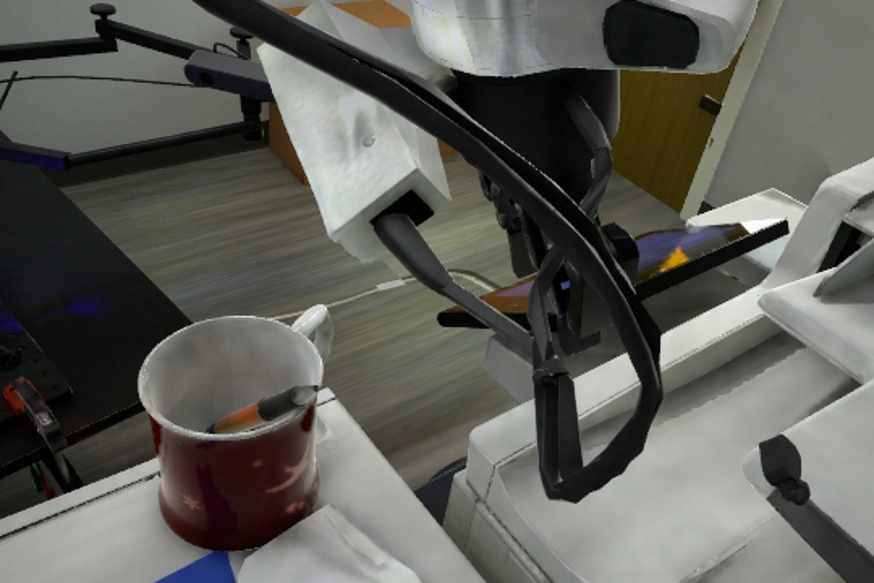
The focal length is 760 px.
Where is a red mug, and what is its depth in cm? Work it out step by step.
Position in the image: (220, 365)
Edge pixels: (230, 315), (258, 547)
Apparent span = √((258 − 230)² + (547 − 315)²) = 234 px
Real span ≈ 12.9 cm
Distance from the camera = focal length × real span ÷ apparent span = 760 × 12.9 ÷ 234 = 41.9 cm
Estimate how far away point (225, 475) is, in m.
0.382
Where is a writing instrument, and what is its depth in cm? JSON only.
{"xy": [243, 423], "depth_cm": 41.5}
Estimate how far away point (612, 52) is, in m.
0.257
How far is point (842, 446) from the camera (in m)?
0.358
